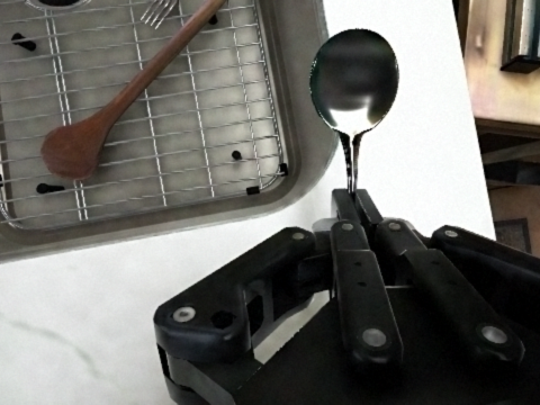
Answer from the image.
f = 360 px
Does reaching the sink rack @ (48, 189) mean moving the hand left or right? left
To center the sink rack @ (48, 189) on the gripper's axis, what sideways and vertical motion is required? 31.8 centimetres to the left, 9.3 centimetres down
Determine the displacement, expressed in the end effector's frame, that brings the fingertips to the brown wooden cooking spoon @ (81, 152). 27.3 centimetres to the left, 4.9 centimetres down, 27.4 centimetres forward
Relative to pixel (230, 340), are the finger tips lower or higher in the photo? higher
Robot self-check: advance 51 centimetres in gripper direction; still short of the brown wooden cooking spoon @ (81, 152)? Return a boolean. false
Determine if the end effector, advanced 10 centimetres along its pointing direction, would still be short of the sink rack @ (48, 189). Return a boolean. true
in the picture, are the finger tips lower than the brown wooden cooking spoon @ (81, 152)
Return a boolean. true
